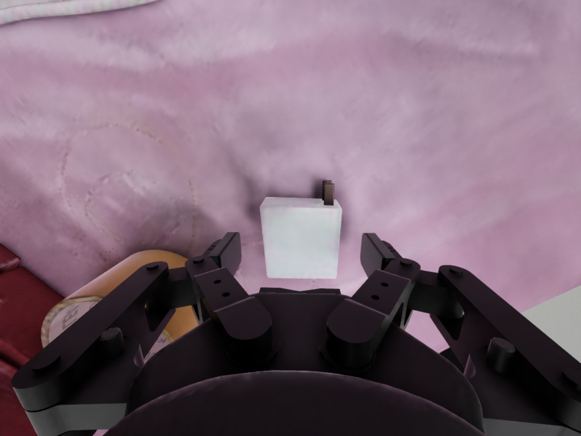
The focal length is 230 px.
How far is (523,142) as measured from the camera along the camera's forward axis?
0.148 m

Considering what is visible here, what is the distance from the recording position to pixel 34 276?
195mm

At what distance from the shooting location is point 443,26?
13.1 centimetres

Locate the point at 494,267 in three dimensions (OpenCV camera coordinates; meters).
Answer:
(0.155, 0.037, 0.175)

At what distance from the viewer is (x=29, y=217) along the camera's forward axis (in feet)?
0.595

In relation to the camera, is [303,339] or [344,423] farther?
[303,339]

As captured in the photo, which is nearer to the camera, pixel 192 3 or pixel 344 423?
pixel 344 423

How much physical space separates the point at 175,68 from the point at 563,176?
261 millimetres

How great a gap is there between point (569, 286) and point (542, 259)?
3.5 centimetres

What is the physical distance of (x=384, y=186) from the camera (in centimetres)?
16.1

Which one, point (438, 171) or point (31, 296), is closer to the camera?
point (438, 171)

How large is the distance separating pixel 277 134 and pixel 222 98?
0.136 feet

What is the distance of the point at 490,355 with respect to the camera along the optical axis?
63 millimetres

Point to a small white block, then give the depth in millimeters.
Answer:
(303, 222), 144 millimeters

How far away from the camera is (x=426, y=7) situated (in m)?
0.129

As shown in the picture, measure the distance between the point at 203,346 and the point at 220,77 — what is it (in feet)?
0.488

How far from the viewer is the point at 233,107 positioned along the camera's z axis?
0.150 meters

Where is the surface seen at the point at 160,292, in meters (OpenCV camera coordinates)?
(-0.057, 0.032, 0.101)
